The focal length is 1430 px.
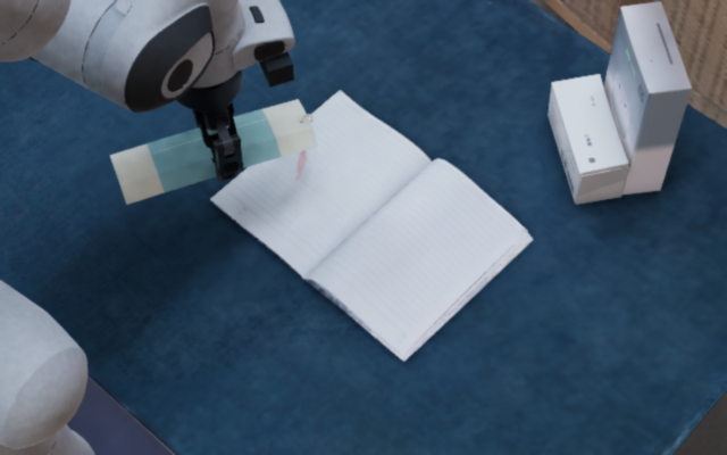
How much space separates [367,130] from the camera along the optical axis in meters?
1.662

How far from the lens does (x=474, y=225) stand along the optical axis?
5.199 ft

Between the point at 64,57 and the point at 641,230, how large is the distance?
0.690 metres

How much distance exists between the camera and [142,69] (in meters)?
1.207

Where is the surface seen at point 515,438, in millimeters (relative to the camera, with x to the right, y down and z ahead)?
(155, 215, 1462)

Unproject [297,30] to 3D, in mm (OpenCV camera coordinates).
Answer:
(-81, -241, 1753)

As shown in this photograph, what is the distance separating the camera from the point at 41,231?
1598 millimetres

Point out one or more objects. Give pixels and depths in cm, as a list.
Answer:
- open notebook (406, 273): 155.1 cm
- tall white box (646, 56): 148.8 cm
- white small box (594, 168): 156.3 cm
- green cream strip (185, 148): 151.0 cm

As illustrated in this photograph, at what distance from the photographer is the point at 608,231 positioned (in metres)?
1.596

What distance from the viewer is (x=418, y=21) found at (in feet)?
5.776

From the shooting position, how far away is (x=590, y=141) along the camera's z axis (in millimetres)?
1583

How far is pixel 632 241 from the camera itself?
1.588m

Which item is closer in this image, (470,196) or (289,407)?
(289,407)

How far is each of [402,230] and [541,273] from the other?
6.24 inches

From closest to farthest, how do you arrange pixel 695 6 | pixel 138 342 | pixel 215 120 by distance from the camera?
pixel 215 120, pixel 138 342, pixel 695 6

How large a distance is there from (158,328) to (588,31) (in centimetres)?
135.4

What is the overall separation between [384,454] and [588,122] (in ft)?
1.445

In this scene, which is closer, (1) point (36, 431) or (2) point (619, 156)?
(1) point (36, 431)
